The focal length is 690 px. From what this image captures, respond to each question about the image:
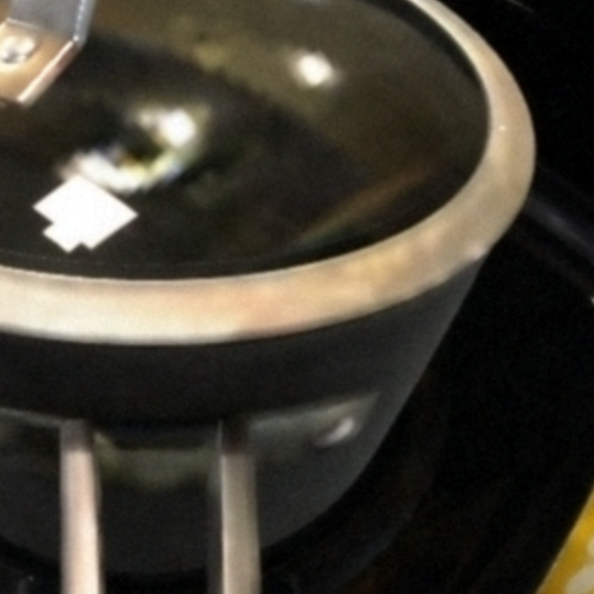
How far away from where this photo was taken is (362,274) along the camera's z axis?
10.2 cm

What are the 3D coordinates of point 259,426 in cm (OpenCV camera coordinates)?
(-0.6, 2.1, 11.1)

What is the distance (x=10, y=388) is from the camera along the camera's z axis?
101mm

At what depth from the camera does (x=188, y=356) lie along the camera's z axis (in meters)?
0.10

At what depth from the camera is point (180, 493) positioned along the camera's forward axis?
0.13 m

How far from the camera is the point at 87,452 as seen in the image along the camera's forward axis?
0.322ft

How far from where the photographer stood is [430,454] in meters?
0.24

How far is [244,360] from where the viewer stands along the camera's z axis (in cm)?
10.0

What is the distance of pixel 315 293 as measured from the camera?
98 mm

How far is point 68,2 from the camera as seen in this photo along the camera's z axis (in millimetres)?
109
